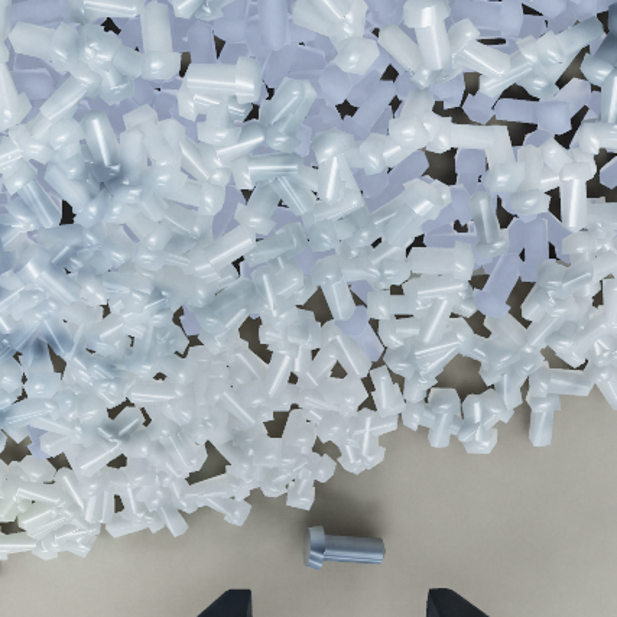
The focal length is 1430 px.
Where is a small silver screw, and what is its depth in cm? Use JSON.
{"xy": [328, 551], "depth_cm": 18.1}
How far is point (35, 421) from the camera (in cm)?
17.1
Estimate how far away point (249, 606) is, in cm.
16.0
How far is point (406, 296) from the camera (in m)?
0.16
